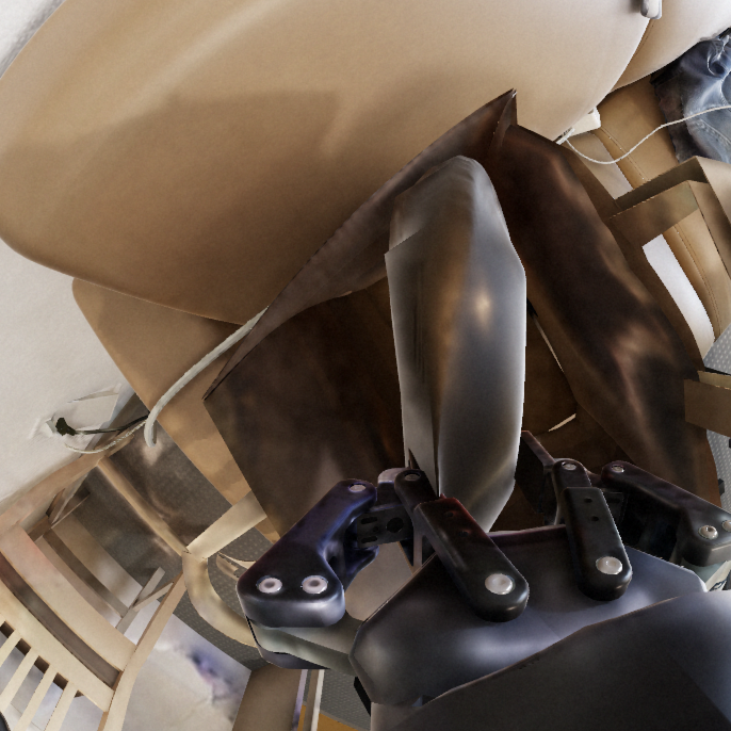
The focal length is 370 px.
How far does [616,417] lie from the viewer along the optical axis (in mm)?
292

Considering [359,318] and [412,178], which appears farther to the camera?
[359,318]

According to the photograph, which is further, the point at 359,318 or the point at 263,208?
the point at 359,318

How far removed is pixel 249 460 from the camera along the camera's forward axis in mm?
188

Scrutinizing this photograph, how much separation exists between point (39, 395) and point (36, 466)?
0.375 m

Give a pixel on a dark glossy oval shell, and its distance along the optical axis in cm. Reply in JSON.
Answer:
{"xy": [474, 371], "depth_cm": 10.8}

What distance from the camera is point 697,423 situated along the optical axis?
0.420ft

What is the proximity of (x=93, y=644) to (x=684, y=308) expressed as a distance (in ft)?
4.395

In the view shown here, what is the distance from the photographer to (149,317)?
27.4cm

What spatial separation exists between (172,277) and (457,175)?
0.171 m

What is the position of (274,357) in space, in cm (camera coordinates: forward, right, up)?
(23.8, -5.9, 0.5)

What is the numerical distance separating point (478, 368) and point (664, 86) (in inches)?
29.06

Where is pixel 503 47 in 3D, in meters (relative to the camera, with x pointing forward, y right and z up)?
(0.166, 0.085, 0.203)

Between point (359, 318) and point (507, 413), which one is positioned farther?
point (359, 318)

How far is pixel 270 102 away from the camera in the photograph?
142mm

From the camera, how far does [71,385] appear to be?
55.8cm

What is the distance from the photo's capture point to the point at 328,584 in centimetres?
6.9

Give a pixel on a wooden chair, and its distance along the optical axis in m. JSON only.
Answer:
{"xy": [31, 596], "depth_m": 0.464}

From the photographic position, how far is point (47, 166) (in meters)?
0.108
